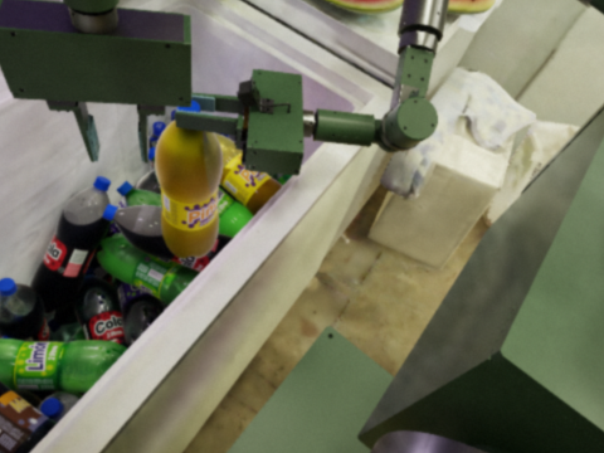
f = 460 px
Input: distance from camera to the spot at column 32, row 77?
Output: 39.8 cm
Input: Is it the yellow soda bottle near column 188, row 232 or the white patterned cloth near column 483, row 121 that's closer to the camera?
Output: the yellow soda bottle
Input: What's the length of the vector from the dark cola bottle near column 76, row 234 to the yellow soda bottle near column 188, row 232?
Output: 33.9 cm
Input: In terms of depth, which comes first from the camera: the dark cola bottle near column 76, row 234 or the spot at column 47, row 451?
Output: the spot at column 47, row 451
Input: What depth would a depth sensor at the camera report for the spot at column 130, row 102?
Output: 43.4 cm
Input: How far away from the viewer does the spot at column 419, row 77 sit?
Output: 60.4 cm
